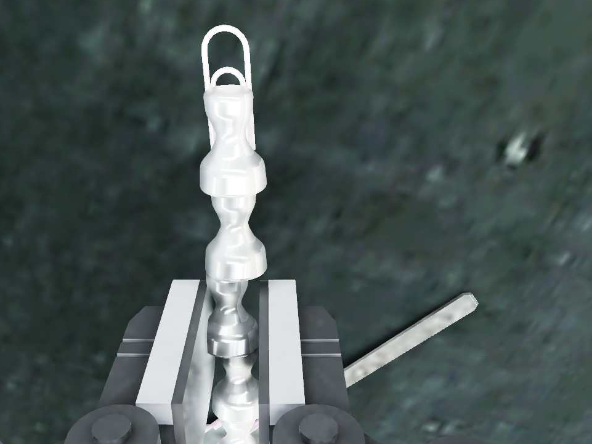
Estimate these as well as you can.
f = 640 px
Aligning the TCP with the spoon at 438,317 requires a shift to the right.
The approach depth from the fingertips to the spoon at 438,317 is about 5.2 cm.
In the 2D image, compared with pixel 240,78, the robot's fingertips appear lower.
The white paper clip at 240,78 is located 4.7 cm from the end effector's fingertips.
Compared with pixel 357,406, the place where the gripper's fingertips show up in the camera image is higher.
